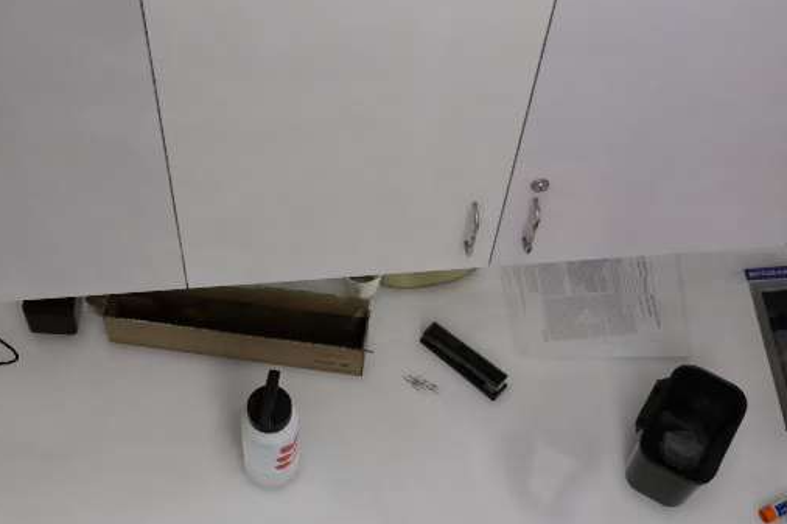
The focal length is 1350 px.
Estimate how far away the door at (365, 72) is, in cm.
150.4
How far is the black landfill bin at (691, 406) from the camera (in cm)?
221.8
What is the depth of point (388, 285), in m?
2.431
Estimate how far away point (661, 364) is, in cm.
236.1
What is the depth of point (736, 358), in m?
2.365
